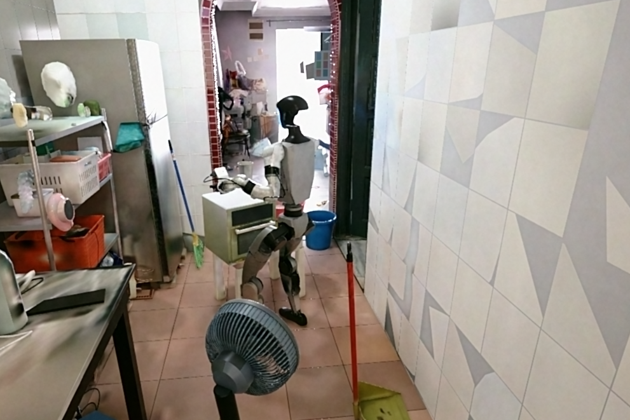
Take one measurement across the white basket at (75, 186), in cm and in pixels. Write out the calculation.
Real size ≈ 27.0 cm
Edge pixels: (42, 178), (99, 176)
Apparent size = √((99 − 42)² + (178 − 176)²) = 57 px
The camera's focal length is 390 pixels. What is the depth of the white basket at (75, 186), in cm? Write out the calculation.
Depth = focal length × real size ÷ apparent size = 390 × 27.0 ÷ 57 = 184.7 cm
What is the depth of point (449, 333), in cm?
147.5
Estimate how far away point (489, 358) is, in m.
1.231
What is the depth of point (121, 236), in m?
2.504
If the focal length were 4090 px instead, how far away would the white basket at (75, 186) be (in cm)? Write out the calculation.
Depth = focal length × real size ÷ apparent size = 4090 × 27.0 ÷ 57 = 1937.4 cm
